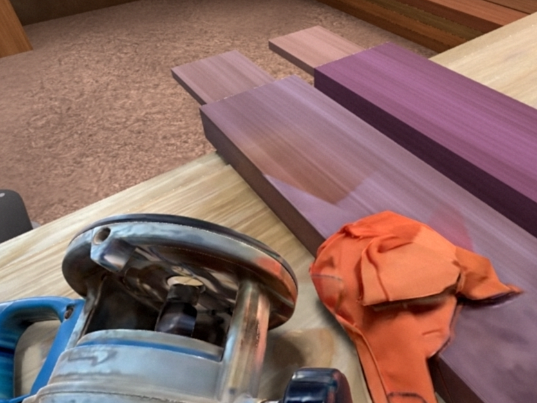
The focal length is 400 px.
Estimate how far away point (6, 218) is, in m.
0.833
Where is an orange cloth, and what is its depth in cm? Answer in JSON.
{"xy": [375, 294], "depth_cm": 25.2}
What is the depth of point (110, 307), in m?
0.255
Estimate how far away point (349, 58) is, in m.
0.547
